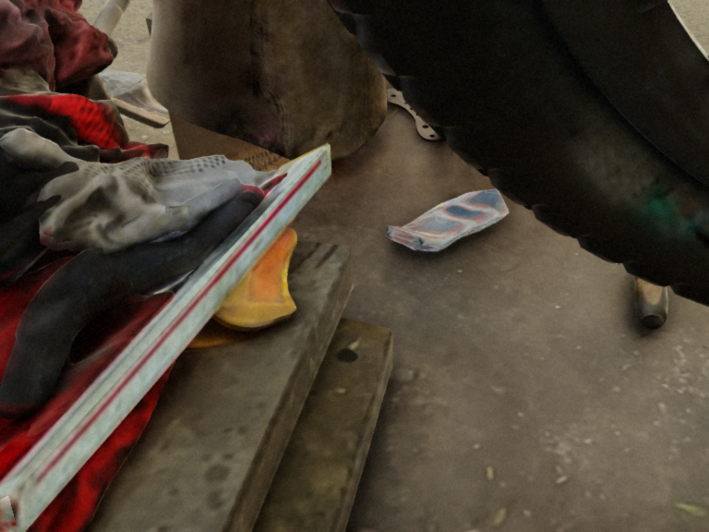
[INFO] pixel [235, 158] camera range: 33.3 inches
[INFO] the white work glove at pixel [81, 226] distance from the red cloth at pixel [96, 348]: 2.6 inches
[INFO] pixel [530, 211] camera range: 24.8 inches
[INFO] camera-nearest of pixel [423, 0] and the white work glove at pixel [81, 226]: pixel [423, 0]
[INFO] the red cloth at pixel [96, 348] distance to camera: 14.4 inches
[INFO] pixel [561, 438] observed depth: 17.2 inches
